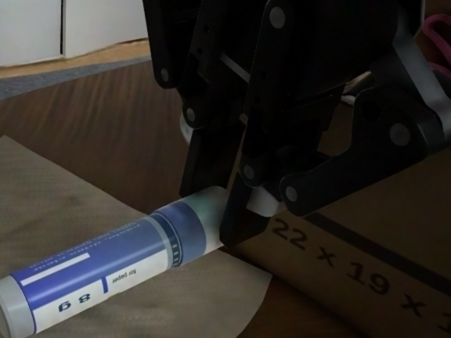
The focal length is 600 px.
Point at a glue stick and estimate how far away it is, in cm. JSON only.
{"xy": [70, 291], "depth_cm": 20.8}
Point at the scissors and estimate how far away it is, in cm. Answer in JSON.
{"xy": [436, 38], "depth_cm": 41.0}
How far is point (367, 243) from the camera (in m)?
0.250
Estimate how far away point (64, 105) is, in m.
0.448
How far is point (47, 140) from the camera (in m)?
0.401
